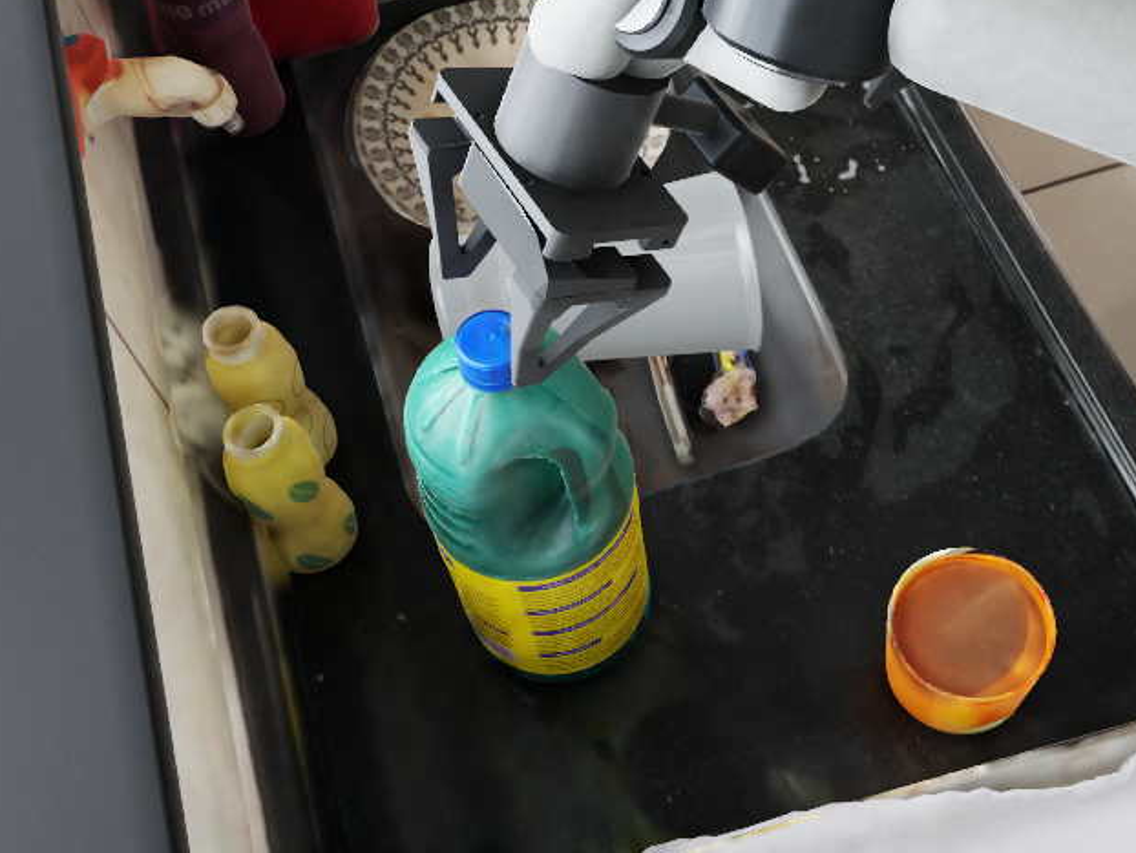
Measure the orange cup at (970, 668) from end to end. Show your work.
Real size ≈ 10.6 cm
Endpoints: (970, 548), (970, 734)
Size in pixels = 734 − 548 = 186 px
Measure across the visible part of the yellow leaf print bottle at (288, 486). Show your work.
Real size ≈ 4.9 cm
Endpoints: (252, 511), (323, 462)
Size in pixels = √((323 − 252)² + (511 − 462)²) = 86 px
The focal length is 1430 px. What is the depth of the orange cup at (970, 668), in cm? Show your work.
Distance from the camera = focal length × real size / size in pixels = 1430 × 10.6 / 186 = 81.5 cm
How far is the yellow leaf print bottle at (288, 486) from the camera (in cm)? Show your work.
Distance from the camera = focal length × real size / size in pixels = 1430 × 4.9 / 86 = 81.5 cm
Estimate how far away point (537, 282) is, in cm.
53.8
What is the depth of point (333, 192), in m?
1.162
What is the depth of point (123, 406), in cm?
73.1
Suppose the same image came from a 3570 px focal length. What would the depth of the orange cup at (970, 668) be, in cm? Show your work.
Distance from the camera = focal length × real size / size in pixels = 3570 × 10.6 / 186 = 203.5 cm
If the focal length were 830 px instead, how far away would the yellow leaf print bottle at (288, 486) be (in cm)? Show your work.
Distance from the camera = focal length × real size / size in pixels = 830 × 4.9 / 86 = 47.3 cm
